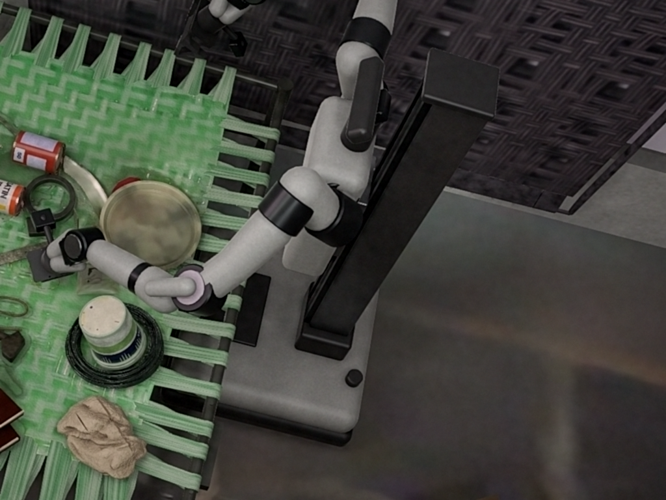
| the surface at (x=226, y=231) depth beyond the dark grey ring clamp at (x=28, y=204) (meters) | 0.42 |
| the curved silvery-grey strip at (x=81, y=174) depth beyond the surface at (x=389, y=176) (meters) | 0.39 |
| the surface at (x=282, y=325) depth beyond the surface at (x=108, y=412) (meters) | 0.56 |
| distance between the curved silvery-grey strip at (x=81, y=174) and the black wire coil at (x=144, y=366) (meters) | 0.49 |
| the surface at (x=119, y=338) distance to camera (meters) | 2.12 |
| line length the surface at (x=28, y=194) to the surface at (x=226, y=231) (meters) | 0.57 |
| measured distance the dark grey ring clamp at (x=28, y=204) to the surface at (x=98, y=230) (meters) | 0.34 |
